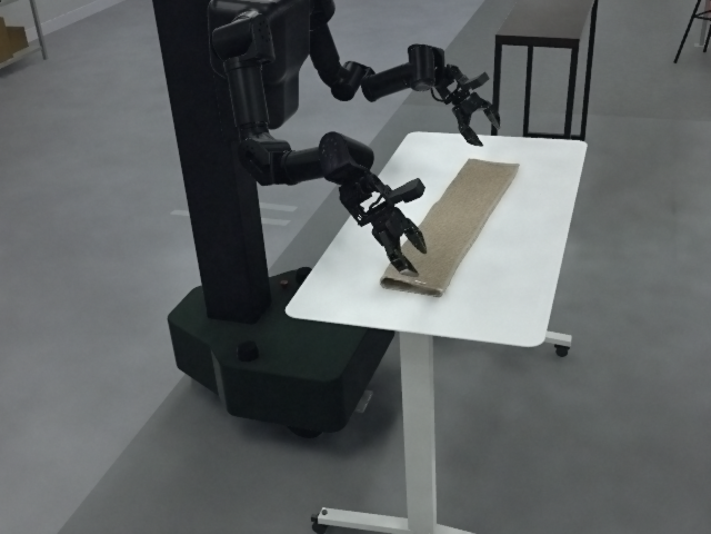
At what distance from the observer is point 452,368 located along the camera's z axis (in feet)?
10.071

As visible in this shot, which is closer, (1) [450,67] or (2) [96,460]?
(1) [450,67]

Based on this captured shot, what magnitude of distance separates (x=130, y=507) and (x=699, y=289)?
7.618ft

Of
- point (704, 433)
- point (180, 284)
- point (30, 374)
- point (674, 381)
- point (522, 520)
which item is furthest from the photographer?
point (180, 284)

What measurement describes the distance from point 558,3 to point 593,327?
65.21 inches

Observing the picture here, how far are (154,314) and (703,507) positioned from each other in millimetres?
2156

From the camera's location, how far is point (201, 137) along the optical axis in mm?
2504

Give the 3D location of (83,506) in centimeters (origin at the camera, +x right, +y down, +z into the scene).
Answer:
(-81.7, 72.0, 257.2)

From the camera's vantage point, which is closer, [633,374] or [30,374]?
[633,374]

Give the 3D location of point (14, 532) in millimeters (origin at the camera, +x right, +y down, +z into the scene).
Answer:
(-994, 774, 2497)

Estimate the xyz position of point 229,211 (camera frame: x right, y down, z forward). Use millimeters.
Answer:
(-384, -167, 2604)

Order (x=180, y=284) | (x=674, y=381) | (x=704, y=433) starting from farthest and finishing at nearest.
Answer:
(x=180, y=284) → (x=674, y=381) → (x=704, y=433)

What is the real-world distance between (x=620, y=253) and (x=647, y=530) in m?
1.603

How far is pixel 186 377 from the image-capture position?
3.109m

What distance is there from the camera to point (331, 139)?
1.903 meters

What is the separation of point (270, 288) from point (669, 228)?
77.51 inches

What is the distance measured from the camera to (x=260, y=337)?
2729mm

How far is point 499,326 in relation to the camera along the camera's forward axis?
189.0cm

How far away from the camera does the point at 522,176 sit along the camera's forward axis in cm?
257.6

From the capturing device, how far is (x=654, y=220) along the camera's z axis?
13.035ft

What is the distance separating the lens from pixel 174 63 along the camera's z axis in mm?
2412

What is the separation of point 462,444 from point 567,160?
95.0cm
